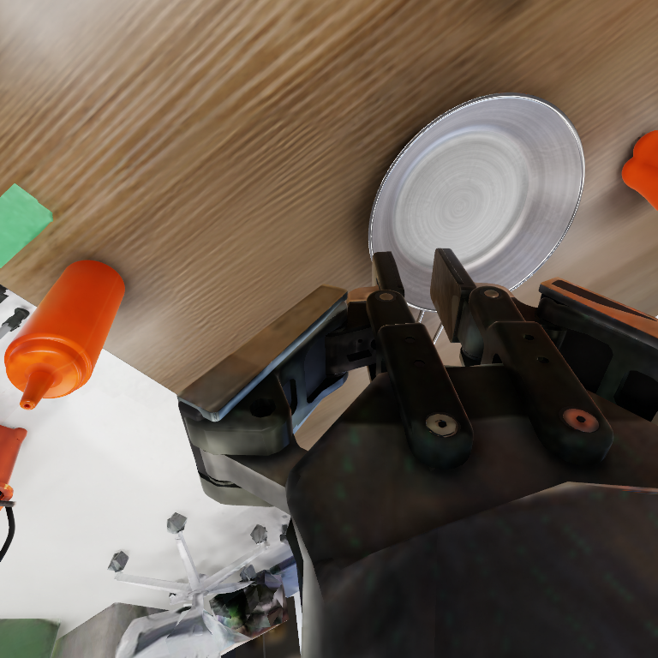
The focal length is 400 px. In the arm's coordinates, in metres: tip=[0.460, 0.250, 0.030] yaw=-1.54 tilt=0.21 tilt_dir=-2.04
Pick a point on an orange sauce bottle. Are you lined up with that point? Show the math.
Orange sauce bottle: at (96, 291)
Spot straight below the gripper: (354, 189)
Error right in the image ≈ -0.151 m
Error up in the image ≈ -0.029 m
Image right, in the arm's axes = (cos(yaw), sin(yaw)) = (cos(-1.54), sin(-1.54)) = (0.031, -1.000)
Image up, in the arm's axes = (-sin(yaw), cos(yaw)) = (1.000, 0.031)
Move = error right × image right + error up × image up = -0.151 × (0.031, -1.000) + (-0.029) × (1.000, 0.031) = (-0.034, 0.150) m
Target = tip + move = (0.460, 0.250) + (-0.034, 0.150) = (0.426, 0.400) m
Length of the move = √((-0.034)² + 0.150²) = 0.154 m
Lined up (within 0.02 m)? 0.154 ≥ 0.02, so no
